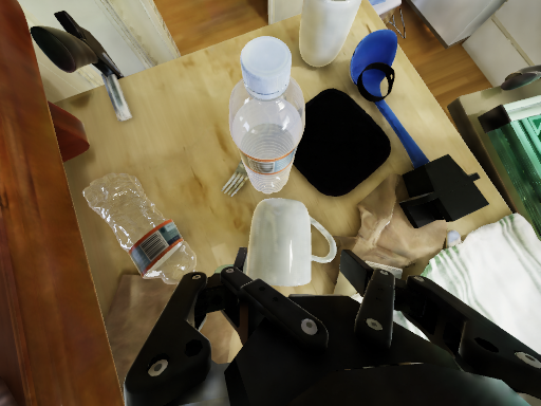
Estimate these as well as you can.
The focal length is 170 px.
Which object has the greater depth, the water bottle at column 258, row 125 or the black pot holder at column 329, row 142?
Options: the water bottle | the black pot holder
the black pot holder
What's the range from the camera to the white mug at column 268, row 238?
Options: 193 millimeters | 113 millimeters
193 millimeters
Tell me the distance between the water bottle at column 258, row 125 and the surface at column 207, row 270.
Options: 232 millimeters | 343 millimeters | 505 millimeters | 158 millimeters
232 millimeters
What distance is there between the black pot holder at column 329, row 142 and the white mug at column 268, row 238?
Options: 97 millimeters | 198 millimeters
198 millimeters
